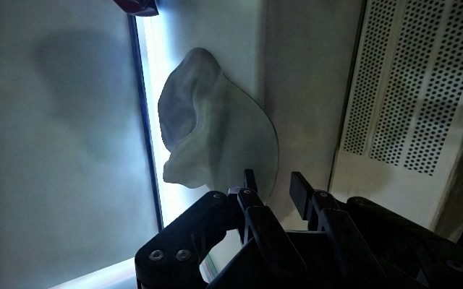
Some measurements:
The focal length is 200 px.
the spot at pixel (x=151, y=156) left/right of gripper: left
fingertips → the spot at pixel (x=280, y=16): 15.9 cm
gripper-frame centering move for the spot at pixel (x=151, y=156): 24.7 cm left and 9.2 cm down
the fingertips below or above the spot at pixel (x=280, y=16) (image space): below
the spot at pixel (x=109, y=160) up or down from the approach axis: down
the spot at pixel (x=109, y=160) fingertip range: 44.6 cm
